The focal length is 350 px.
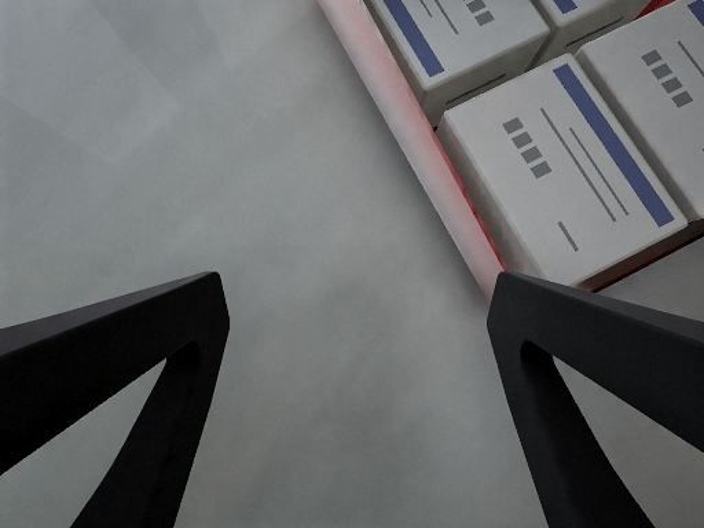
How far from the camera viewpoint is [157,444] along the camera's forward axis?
0.173 ft

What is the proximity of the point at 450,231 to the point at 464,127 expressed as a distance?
33 mm

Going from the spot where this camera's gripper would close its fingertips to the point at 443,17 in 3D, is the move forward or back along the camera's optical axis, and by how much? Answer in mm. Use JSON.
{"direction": "forward", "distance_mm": 21}

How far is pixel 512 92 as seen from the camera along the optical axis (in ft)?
0.30

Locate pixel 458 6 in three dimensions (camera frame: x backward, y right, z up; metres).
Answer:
(-0.095, 0.029, 0.071)

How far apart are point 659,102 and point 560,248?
0.05 metres

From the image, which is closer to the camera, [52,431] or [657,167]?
[52,431]

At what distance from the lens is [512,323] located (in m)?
0.06

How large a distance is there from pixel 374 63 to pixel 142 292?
0.299 feet

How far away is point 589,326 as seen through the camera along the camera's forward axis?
1.73 inches

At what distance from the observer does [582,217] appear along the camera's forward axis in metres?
0.08

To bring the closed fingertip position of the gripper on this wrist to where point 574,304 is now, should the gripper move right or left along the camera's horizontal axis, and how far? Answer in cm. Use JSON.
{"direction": "right", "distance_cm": 2.9}

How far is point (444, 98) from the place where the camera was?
0.326 feet

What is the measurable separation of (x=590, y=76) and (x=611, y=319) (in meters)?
0.09

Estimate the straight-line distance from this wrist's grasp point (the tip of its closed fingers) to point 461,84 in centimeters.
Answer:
6.8

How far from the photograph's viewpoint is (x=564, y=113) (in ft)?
0.29

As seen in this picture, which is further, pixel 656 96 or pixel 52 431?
pixel 656 96

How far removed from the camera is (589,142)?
0.09 meters

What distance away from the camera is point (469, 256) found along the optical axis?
104 mm

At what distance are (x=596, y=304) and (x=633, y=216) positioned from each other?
0.06m

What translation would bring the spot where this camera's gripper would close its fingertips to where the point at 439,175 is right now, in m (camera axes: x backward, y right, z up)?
(-0.024, 0.023, 0.032)

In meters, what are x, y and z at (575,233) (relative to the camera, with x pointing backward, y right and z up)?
(-0.084, 0.054, 0.008)

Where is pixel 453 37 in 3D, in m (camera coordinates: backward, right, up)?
(-0.093, 0.027, 0.061)

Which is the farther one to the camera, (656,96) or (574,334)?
(656,96)

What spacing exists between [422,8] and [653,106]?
6.5 centimetres
